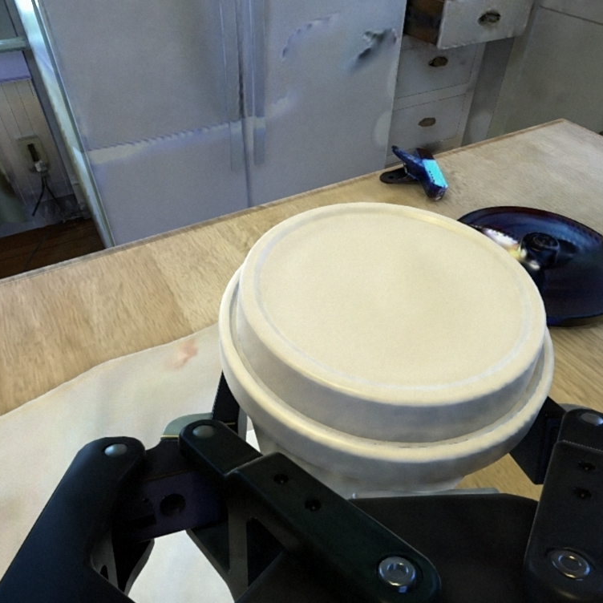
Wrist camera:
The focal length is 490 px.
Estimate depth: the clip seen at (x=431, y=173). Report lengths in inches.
19 inches.

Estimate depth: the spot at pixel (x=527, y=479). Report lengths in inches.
11 inches.

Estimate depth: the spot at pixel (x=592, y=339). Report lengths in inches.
14 inches.

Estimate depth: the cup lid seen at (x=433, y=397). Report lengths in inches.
4 inches.

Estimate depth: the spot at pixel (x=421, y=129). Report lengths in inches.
72 inches.

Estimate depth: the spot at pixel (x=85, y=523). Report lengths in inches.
3 inches.

